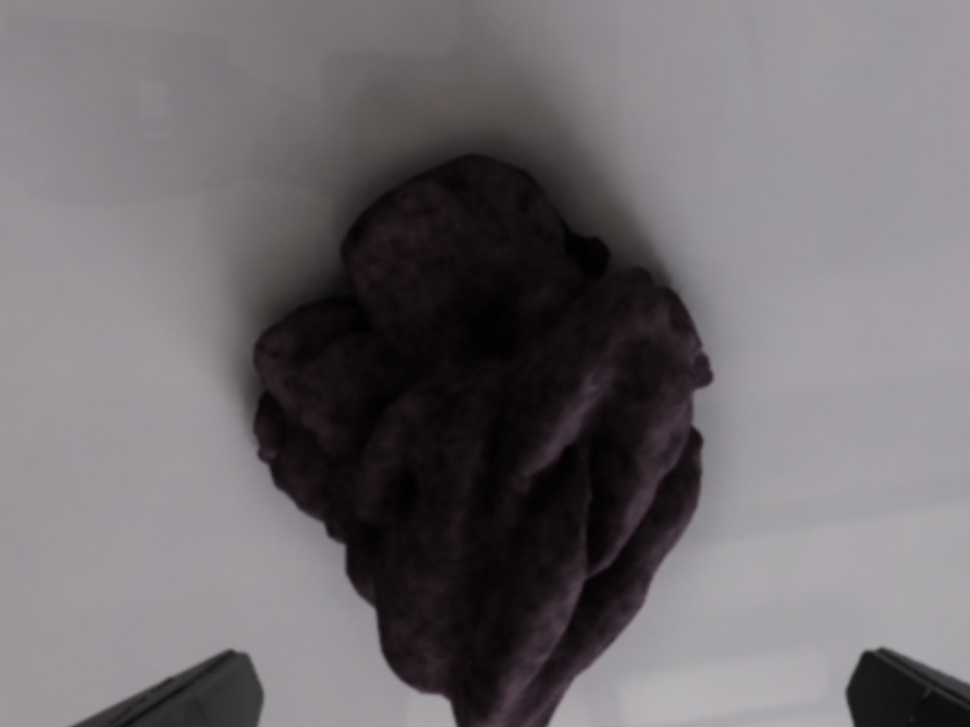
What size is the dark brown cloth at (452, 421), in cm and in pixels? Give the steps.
Real span ~ 8.1 cm
Edge pixels: (308, 302), (649, 584)
Span in pixels = sqrt((649 - 308)**2 + (584 - 302)**2) = 442 px
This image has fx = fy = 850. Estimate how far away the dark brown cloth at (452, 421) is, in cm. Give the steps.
Distance = focal length * real span / span in pixels = 850 * 8.1 / 442 = 15.6 cm
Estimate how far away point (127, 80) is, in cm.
14.5
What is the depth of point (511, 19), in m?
0.14
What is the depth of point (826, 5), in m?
0.14
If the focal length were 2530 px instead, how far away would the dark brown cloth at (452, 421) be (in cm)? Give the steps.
Distance = focal length * real span / span in pixels = 2530 * 8.1 / 442 = 46.4 cm
